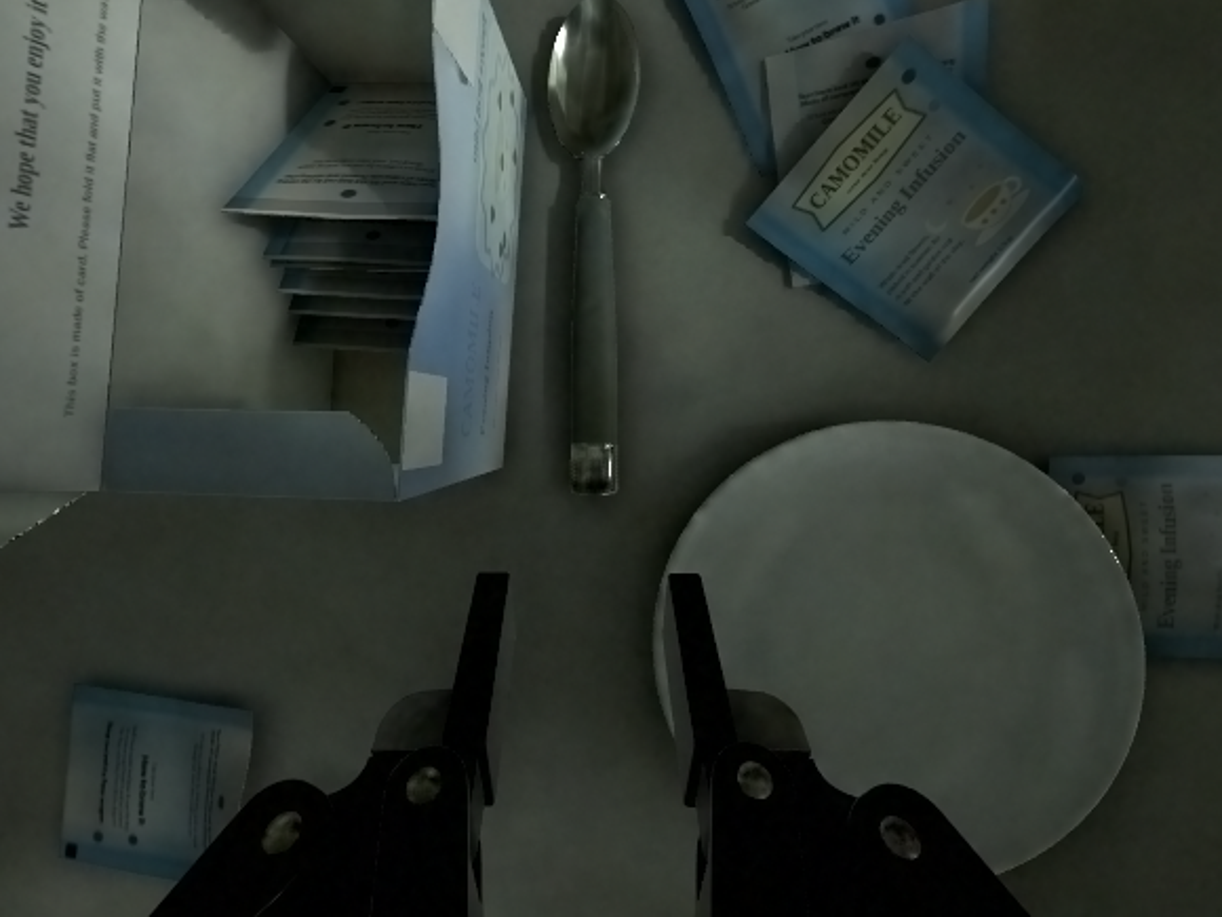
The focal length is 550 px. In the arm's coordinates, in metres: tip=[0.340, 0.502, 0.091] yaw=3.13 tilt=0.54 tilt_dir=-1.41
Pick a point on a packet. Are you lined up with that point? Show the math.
Packet: pixel (119, 797)
Spot straight below the gripper: (606, 535)
Offset right in the image ≈ -0.179 m
Offset up in the image ≈ -0.100 m
Image right, in the arm's axes = (cos(yaw), sin(yaw)) = (cos(3.13), sin(3.13)) = (-1.000, 0.012)
Image up, in the arm's axes = (-sin(yaw), cos(yaw)) = (-0.012, -1.000)
Move = offset right × image right + offset up × image up = -0.179 × (-1.000, 0.012) + (-0.100) × (-0.012, -1.000) = (0.180, 0.098) m
New position = tip + move = (0.340, 0.502) + (0.180, 0.098) = (0.520, 0.600) m
Distance to move = √(0.180² + 0.098²) = 0.205 m
Lined up (within 0.02 m)? 0.205 ≥ 0.02, so no
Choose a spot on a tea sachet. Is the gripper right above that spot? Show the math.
Tea sachet: pixel (864, 192)
Spot straight below the gripper: (606, 535)
Offset right in the image ≈ 0.082 m
Offset up in the image ≈ 0.113 m
Image right, in the arm's axes = (cos(yaw), sin(yaw)) = (cos(3.13), sin(3.13)) = (-1.000, 0.012)
Image up, in the arm's axes = (-sin(yaw), cos(yaw)) = (-0.012, -1.000)
Move = offset right × image right + offset up × image up = 0.082 × (-1.000, 0.012) + 0.113 × (-0.012, -1.000) = (-0.083, -0.112) m
New position = tip + move = (0.340, 0.502) + (-0.083, -0.112) = (0.257, 0.390) m
Distance to move = √((-0.083)² + (-0.112)²) = 0.139 m
Lined up (within 0.02 m)? 0.139 ≥ 0.02, so no
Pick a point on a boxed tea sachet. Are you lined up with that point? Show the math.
Boxed tea sachet: pixel (359, 146)
Spot straight below the gripper: (606, 535)
Offset right in the image ≈ -0.067 m
Offset up in the image ≈ 0.117 m
Image right, in the arm's axes = (cos(yaw), sin(yaw)) = (cos(3.13), sin(3.13)) = (-1.000, 0.012)
Image up, in the arm's axes = (-sin(yaw), cos(yaw)) = (-0.012, -1.000)
Move = offset right × image right + offset up × image up = -0.067 × (-1.000, 0.012) + 0.117 × (-0.012, -1.000) = (0.066, -0.118) m
New position = tip + move = (0.340, 0.502) + (0.066, -0.118) = (0.406, 0.384) m
Distance to move = √(0.066² + (-0.118)²) = 0.135 m
Lined up (within 0.02 m)? 0.135 ≥ 0.02, so no
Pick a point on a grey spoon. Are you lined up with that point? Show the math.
Grey spoon: pixel (597, 91)
Spot straight below the gripper: (606, 535)
Offset right in the image ≈ -0.004 m
Offset up in the image ≈ 0.153 m
Image right, in the arm's axes = (cos(yaw), sin(yaw)) = (cos(3.13), sin(3.13)) = (-1.000, 0.012)
Image up, in the arm's axes = (-sin(yaw), cos(yaw)) = (-0.012, -1.000)
Move = offset right × image right + offset up × image up = -0.004 × (-1.000, 0.012) + 0.153 × (-0.012, -1.000) = (0.002, -0.153) m
New position = tip + move = (0.340, 0.502) + (0.002, -0.153) = (0.342, 0.349) m
Distance to move = √(0.002² + (-0.153)²) = 0.153 m
Lined up (within 0.02 m)? 0.153 ≥ 0.02, so no
